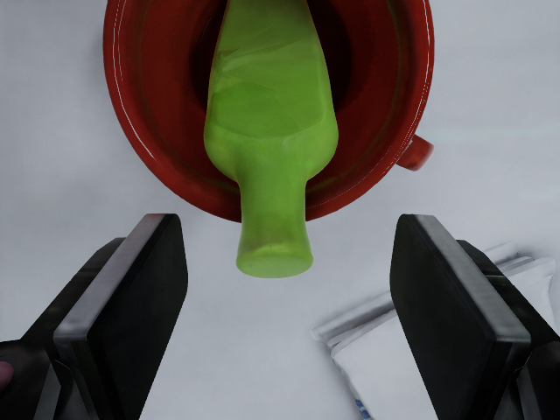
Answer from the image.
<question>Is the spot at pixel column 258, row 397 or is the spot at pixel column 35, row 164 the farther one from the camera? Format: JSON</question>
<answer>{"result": "spot at pixel column 258, row 397"}</answer>
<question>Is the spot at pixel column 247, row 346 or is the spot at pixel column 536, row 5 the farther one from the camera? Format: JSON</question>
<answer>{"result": "spot at pixel column 247, row 346"}</answer>
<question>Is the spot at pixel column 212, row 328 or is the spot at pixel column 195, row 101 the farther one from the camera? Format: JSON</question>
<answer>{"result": "spot at pixel column 212, row 328"}</answer>
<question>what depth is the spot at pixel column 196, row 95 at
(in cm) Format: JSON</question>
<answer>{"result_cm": 16.9}</answer>
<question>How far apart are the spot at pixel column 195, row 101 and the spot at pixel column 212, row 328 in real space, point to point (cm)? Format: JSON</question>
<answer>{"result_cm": 15.4}</answer>
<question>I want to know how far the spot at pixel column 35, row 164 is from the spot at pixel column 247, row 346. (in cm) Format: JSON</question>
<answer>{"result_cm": 17.4}</answer>
